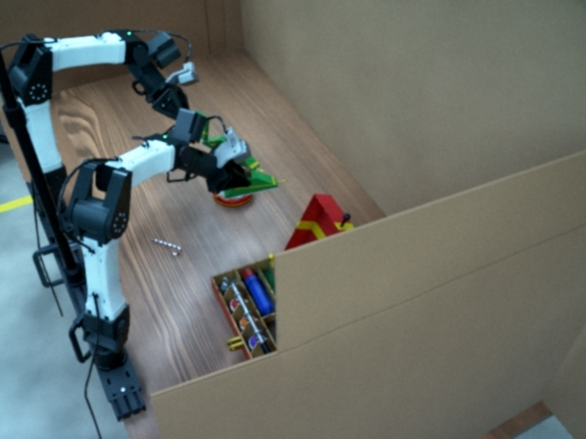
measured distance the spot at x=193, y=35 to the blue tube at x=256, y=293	1.1 m.
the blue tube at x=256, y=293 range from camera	1.6 m.
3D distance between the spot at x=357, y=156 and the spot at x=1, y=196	1.8 m.
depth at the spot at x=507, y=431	1.4 m.
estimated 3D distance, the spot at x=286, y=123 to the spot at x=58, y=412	1.2 m.
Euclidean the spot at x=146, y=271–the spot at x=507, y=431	0.9 m.
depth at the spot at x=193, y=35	2.3 m.
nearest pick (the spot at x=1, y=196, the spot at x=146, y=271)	The spot at x=146, y=271.
